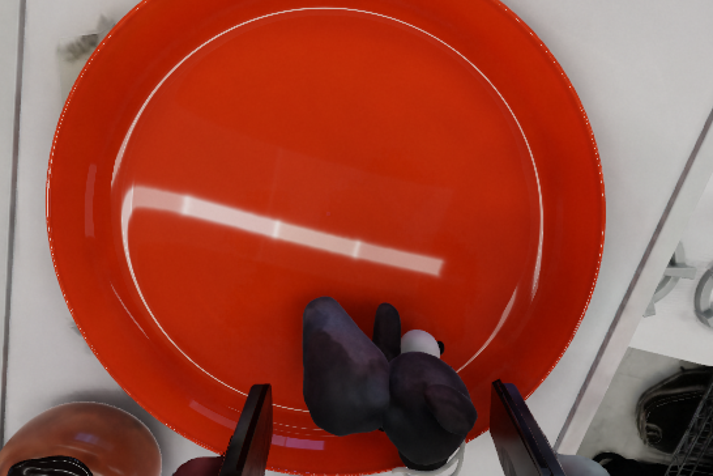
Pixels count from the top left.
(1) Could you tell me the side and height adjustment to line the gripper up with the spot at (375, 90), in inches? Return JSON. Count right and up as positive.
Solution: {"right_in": -0.1, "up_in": 4.1}
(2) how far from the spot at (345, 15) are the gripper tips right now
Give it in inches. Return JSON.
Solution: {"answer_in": 5.1}
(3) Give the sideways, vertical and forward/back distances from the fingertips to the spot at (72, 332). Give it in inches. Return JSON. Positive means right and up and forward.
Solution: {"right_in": -4.9, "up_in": 0.5, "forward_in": 0.7}
